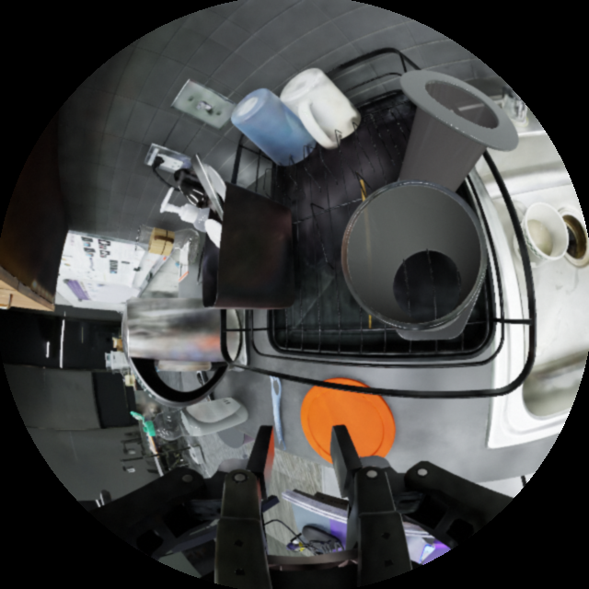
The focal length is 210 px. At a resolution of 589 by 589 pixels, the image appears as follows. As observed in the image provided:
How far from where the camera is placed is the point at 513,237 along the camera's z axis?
197 millimetres

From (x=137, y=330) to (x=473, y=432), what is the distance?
486 millimetres

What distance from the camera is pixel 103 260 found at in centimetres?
97.9

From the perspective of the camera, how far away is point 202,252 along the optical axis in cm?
59.6

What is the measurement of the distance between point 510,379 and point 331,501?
0.52m

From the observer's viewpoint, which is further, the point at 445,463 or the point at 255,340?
the point at 255,340

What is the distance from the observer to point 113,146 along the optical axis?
22.6 centimetres

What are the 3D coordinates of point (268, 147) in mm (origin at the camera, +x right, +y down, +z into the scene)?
(-39, -218, 251)

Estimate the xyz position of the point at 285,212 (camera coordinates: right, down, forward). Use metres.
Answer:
(-0.012, -0.116, 0.276)

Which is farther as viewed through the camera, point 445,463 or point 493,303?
point 445,463

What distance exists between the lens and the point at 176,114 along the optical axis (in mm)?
223

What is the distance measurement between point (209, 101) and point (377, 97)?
10.81 inches

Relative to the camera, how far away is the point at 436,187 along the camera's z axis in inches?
2.45

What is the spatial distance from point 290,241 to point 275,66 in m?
0.29

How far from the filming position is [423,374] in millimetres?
199

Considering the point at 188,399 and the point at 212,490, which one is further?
the point at 188,399

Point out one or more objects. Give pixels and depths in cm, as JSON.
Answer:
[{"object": "grey cup", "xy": [419, 207], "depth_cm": 9.1}, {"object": "steel electric kettle", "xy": [196, 345], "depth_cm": 32.7}, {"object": "white mug", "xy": [321, 114], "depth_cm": 19.8}, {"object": "blue beaker", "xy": [270, 125], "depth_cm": 20.9}, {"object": "grey flanged cylinder", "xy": [447, 132], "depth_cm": 6.8}, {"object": "black dish rack", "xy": [478, 393], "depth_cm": 7.7}]

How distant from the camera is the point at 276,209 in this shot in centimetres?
26.4
